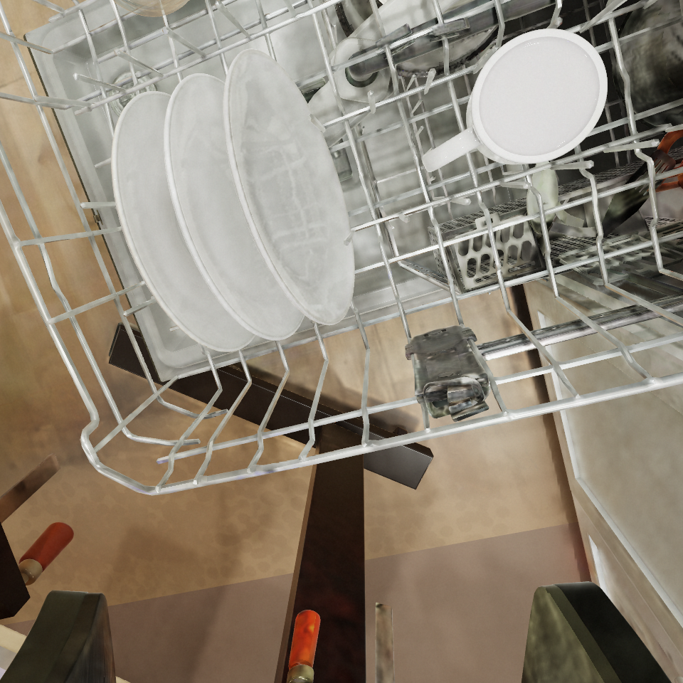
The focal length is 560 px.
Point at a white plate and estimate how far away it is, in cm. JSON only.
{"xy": [282, 200], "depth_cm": 40.5}
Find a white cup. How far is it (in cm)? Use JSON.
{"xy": [551, 73], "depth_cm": 36.3}
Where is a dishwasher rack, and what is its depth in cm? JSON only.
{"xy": [366, 73], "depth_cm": 46.4}
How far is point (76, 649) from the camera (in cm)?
6.4
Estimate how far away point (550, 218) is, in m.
0.66
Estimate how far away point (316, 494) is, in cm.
80.8
